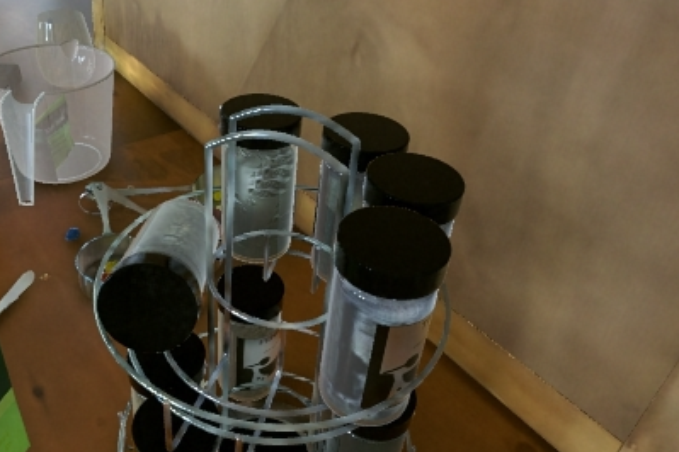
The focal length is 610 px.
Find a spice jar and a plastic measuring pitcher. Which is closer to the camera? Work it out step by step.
Spice jar: pixel (368, 299), depth ≈ 23.0 cm
Plastic measuring pitcher: pixel (41, 121), depth ≈ 60.7 cm
Depths: 23.0 < 60.7
Closer: spice jar
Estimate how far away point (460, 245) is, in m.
0.449
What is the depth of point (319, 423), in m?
0.236
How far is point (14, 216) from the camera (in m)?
0.617
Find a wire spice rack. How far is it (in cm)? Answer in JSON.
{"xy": [307, 425], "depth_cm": 23.5}
